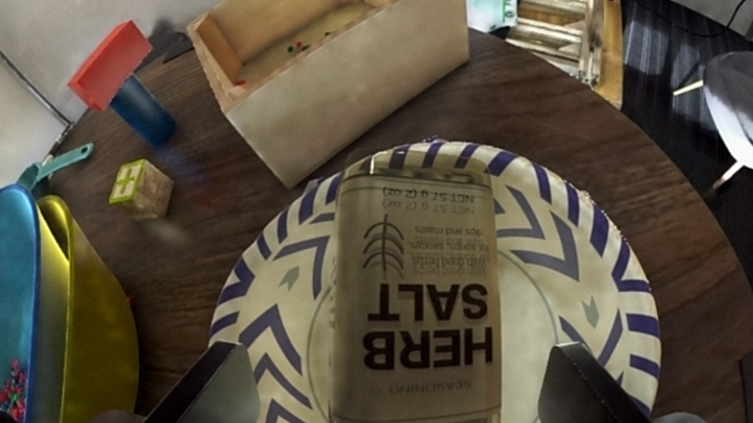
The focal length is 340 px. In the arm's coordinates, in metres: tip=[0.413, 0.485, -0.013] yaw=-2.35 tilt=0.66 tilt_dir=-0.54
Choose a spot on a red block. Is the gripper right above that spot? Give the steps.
Red block: at (110, 69)
Spot straight below the gripper: (421, 368)
Offset right in the image ≈ -0.196 m
Offset up in the image ≈ 0.148 m
Image right, in the arm's axes = (cos(yaw), sin(yaw)) = (cos(-2.35), sin(-2.35)) = (-0.703, -0.711)
Image up, in the arm's axes = (-sin(yaw), cos(yaw)) = (0.711, -0.703)
Move = offset right × image right + offset up × image up = -0.196 × (-0.703, -0.711) + 0.148 × (0.711, -0.703) = (0.243, 0.035) m
Target = tip + move = (0.413, 0.485) + (0.243, 0.035) = (0.656, 0.520) m
Length of the move = √(0.243² + 0.035²) = 0.246 m
Lined up (within 0.02 m)? 0.246 ≥ 0.02, so no
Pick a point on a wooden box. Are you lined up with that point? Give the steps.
Wooden box: at (410, 45)
Spot straight below the gripper: (421, 368)
Offset right in the image ≈ 0.001 m
Offset up in the image ≈ 0.143 m
Image right, in the arm's axes = (cos(yaw), sin(yaw)) = (cos(-2.35), sin(-2.35)) = (-0.703, -0.711)
Image up, in the arm's axes = (-sin(yaw), cos(yaw)) = (0.711, -0.703)
Move = offset right × image right + offset up × image up = 0.001 × (-0.703, -0.711) + 0.143 × (0.711, -0.703) = (0.101, -0.101) m
Target = tip + move = (0.413, 0.485) + (0.101, -0.101) = (0.514, 0.384) m
Length of the move = √(0.101² + (-0.101)²) = 0.143 m
Lined up (within 0.02 m)? 0.143 ≥ 0.02, so no
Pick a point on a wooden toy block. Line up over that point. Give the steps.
Wooden toy block: at (143, 183)
Spot straight below the gripper: (421, 368)
Offset right in the image ≈ -0.166 m
Offset up in the image ≈ 0.086 m
Image right, in the arm's axes = (cos(yaw), sin(yaw)) = (cos(-2.35), sin(-2.35)) = (-0.703, -0.711)
Image up, in the arm's axes = (-sin(yaw), cos(yaw)) = (0.711, -0.703)
Move = offset right × image right + offset up × image up = -0.166 × (-0.703, -0.711) + 0.086 × (0.711, -0.703) = (0.178, 0.058) m
Target = tip + move = (0.413, 0.485) + (0.178, 0.058) = (0.591, 0.543) m
Length of the move = √(0.178² + 0.058²) = 0.187 m
Lined up already (within 0.02 m)? 0.187 ≥ 0.02, so no
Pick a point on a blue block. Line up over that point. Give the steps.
Blue block: at (138, 96)
Spot straight below the gripper: (421, 368)
Offset right in the image ≈ -0.194 m
Offset up in the image ≈ 0.150 m
Image right, in the arm's axes = (cos(yaw), sin(yaw)) = (cos(-2.35), sin(-2.35)) = (-0.703, -0.711)
Image up, in the arm's axes = (-sin(yaw), cos(yaw)) = (0.711, -0.703)
Move = offset right × image right + offset up × image up = -0.194 × (-0.703, -0.711) + 0.150 × (0.711, -0.703) = (0.243, 0.032) m
Target = tip + move = (0.413, 0.485) + (0.243, 0.032) = (0.656, 0.517) m
Length of the move = √(0.243² + 0.032²) = 0.245 m
Lined up already (within 0.02 m)? 0.245 ≥ 0.02, so no
